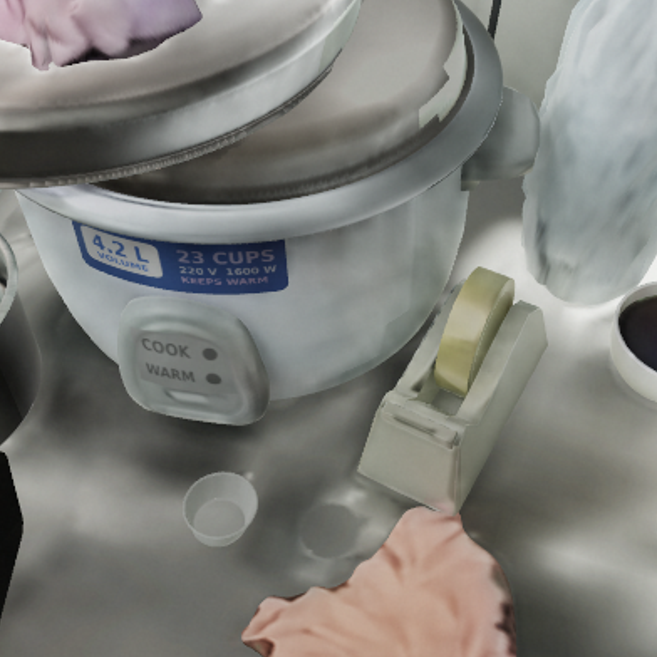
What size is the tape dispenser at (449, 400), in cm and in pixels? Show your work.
Actual span ≈ 17.8 cm
Edges: (400, 493), (514, 280)
Apparent span = sqrt((514 - 400)^2 + (493 - 280)^2) = 242 px
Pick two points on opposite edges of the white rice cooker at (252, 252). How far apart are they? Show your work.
Actual span ≈ 35.6 cm
Edges: (85, 330), (539, 120)
Apparent span = sqrt((539 - 85)^2 + (330 - 120)^2) = 500 px
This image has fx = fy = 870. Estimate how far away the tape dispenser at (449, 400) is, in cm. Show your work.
Depth = focal length * actual span / apparent span = 870 * 17.8 / 242 = 64.0 cm
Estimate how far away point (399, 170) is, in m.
0.532
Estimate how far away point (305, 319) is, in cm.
58.2
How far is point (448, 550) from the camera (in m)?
0.602
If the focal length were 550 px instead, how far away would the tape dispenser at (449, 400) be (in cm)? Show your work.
Depth = focal length * actual span / apparent span = 550 * 17.8 / 242 = 40.5 cm
